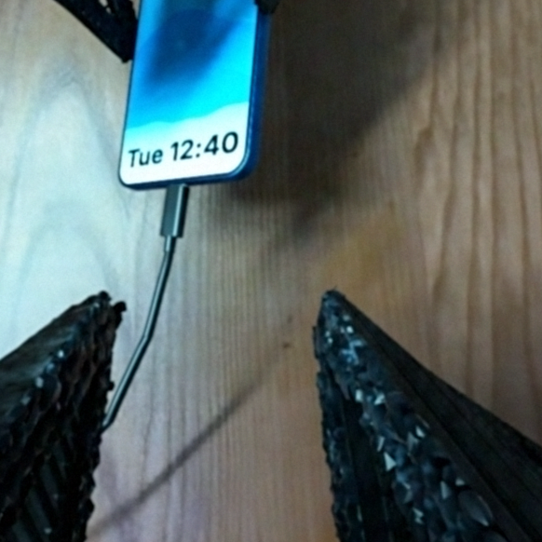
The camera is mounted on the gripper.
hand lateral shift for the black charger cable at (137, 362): left 3.1 centimetres
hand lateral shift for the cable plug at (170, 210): left 1.9 centimetres
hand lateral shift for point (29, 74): left 12.4 centimetres
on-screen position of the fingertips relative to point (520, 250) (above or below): below
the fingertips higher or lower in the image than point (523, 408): higher
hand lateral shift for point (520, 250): right 18.2 centimetres
